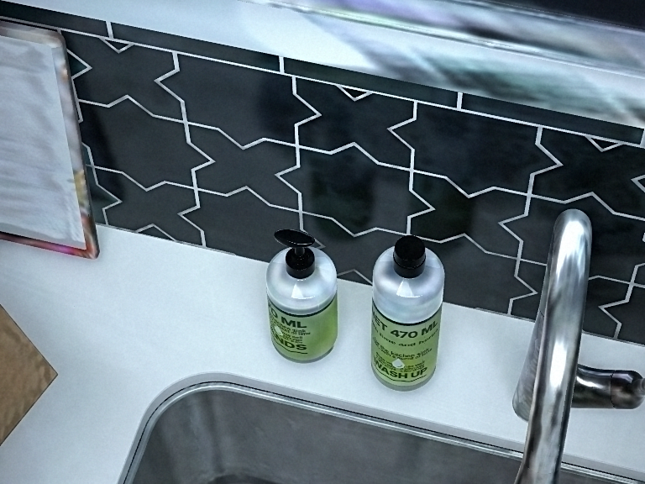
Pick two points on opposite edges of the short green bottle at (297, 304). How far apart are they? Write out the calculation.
Real size ~ 6.6 cm
Opposite edges: (268, 306), (337, 303)
Size in the image = sqrt((337 - 268)**2 + (306 - 303)**2) = 69 px
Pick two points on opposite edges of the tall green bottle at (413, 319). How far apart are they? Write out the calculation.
Real size ~ 6.3 cm
Opposite edges: (372, 317), (440, 321)
Size in the image = sqrt((440 - 372)**2 + (321 - 317)**2) = 68 px
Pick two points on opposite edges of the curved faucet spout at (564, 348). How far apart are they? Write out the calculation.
Real size ~ 2.8 cm
Opposite edges: (540, 345), (579, 351)
Size in the image = sqrt((579 - 540)**2 + (351 - 345)**2) = 39 px
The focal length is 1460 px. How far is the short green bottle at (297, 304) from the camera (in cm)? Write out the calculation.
Distance from the camera = focal length * real size / size in the image = 1460 * 6.6 / 69 = 139.7 cm
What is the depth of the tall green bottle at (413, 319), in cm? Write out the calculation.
Distance from the camera = focal length * real size / size in the image = 1460 * 6.3 / 68 = 135.3 cm
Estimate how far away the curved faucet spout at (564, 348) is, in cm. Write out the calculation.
Distance from the camera = focal length * real size / size in the image = 1460 * 2.8 / 39 = 104.8 cm
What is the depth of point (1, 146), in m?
1.417
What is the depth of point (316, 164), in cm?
134.7
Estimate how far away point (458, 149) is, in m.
1.271
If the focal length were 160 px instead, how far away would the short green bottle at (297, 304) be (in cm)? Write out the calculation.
Distance from the camera = focal length * real size / size in the image = 160 * 6.6 / 69 = 15.3 cm
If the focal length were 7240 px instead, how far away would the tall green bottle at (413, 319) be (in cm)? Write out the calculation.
Distance from the camera = focal length * real size / size in the image = 7240 * 6.3 / 68 = 670.8 cm
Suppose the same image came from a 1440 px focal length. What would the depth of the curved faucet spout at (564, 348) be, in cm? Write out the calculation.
Distance from the camera = focal length * real size / size in the image = 1440 * 2.8 / 39 = 103.4 cm
